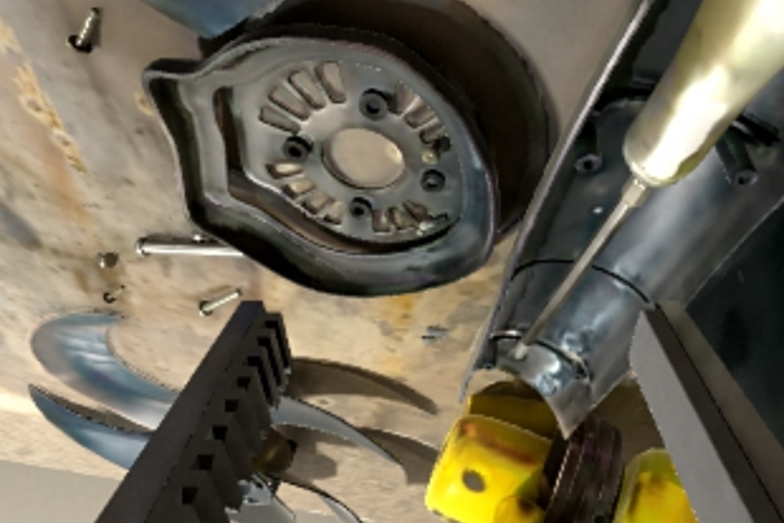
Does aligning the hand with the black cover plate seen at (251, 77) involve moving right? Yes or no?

No.

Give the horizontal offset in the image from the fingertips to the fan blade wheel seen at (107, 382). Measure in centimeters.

Left by 28.0 centimeters.

